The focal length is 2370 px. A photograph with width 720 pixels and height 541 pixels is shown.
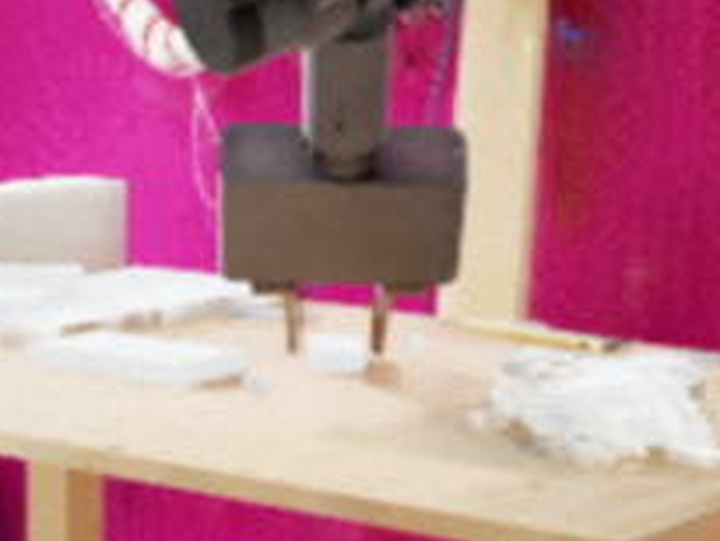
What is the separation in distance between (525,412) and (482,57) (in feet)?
1.469

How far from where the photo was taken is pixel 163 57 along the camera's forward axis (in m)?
1.863

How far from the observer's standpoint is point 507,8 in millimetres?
1598

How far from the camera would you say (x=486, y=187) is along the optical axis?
161.2 cm

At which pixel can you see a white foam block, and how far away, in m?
(103, 360), 1.379 m

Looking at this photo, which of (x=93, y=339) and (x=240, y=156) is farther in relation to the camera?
(x=93, y=339)

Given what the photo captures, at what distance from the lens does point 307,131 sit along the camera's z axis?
1282mm

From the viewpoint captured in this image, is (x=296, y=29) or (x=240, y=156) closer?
(x=296, y=29)

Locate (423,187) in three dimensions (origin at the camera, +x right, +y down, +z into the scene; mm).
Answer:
(35, -45, 1298)

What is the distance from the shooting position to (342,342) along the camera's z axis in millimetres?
1439

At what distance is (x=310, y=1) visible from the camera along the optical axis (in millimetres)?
1158

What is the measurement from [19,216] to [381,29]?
553 mm

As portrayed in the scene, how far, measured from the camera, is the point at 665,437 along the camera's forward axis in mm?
1209

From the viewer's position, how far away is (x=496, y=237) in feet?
5.276

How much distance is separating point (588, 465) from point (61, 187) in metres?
0.688

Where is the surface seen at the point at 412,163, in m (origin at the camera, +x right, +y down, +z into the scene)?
(0.029, -0.059, 1.308)

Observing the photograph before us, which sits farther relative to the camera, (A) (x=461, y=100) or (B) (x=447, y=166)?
(A) (x=461, y=100)

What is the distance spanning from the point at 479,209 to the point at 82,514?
0.410m
